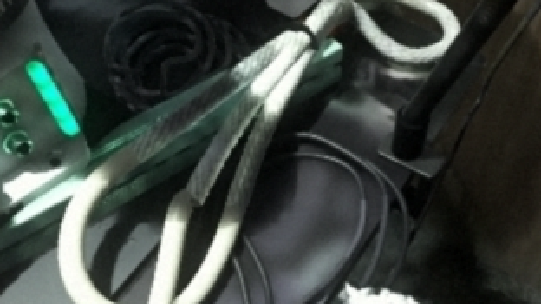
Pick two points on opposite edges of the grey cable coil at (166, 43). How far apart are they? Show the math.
True size ≈ 11.2 cm
Opposite edges: (107, 74), (217, 17)
Apparent size = √((217 − 107)² + (74 − 17)²) = 124 px
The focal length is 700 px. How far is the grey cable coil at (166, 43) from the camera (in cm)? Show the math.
Depth = focal length × true size / apparent size = 700 × 11.2 / 124 = 63.2 cm
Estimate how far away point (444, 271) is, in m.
1.518
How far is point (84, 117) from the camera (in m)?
0.525
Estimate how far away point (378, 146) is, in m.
0.601
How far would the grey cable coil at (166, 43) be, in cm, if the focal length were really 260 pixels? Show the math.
Depth = focal length × true size / apparent size = 260 × 11.2 / 124 = 23.5 cm
